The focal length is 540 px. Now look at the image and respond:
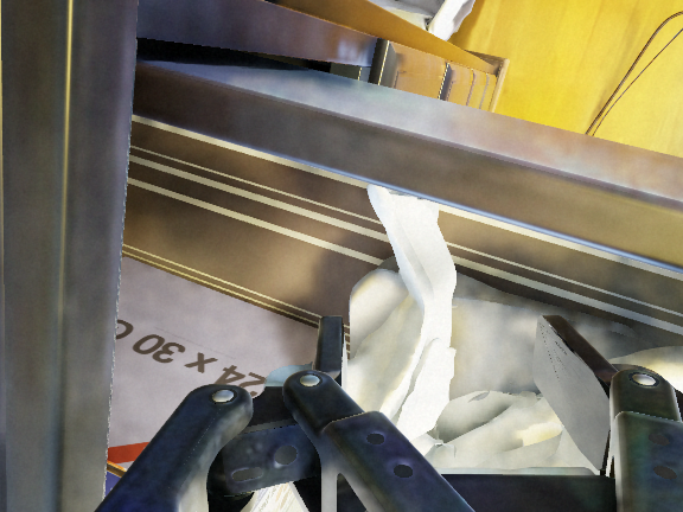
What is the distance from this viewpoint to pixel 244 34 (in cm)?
17.1

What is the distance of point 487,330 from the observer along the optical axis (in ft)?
0.75

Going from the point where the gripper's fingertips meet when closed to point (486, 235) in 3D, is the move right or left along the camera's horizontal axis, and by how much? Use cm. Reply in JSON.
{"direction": "right", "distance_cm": 4.1}

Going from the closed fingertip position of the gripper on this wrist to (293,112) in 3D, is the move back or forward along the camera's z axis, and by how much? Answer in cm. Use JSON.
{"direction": "back", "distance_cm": 3.8}

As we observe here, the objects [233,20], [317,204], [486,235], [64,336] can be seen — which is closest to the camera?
[64,336]

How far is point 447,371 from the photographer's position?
0.23 m

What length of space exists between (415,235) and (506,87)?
107.1 centimetres

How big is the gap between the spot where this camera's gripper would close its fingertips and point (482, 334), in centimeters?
6.6

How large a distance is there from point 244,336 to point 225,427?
0.18 m

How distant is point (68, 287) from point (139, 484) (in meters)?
0.04

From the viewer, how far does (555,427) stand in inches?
8.04

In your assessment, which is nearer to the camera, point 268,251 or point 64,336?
point 64,336

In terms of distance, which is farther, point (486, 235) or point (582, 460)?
point (486, 235)

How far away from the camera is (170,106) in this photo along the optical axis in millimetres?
144

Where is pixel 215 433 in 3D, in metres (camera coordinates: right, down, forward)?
(-0.024, 0.034, 0.103)

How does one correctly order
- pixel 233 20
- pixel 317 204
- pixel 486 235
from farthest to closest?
pixel 317 204
pixel 486 235
pixel 233 20

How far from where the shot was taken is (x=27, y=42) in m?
0.10

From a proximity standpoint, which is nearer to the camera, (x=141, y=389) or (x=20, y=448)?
(x=20, y=448)

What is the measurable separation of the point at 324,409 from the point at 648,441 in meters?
0.06

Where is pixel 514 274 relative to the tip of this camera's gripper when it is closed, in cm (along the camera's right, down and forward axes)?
(5.5, -1.7, 9.6)

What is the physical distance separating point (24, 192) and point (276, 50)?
11.5cm

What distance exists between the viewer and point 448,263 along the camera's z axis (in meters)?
0.22

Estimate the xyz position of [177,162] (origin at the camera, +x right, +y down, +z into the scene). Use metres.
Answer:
(-0.095, -0.054, 0.313)

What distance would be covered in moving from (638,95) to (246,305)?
1.06 metres

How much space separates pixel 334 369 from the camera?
5.12 inches

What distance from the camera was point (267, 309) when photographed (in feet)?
1.05

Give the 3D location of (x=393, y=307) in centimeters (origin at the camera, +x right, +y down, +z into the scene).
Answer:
(2.3, 2.3, 24.8)
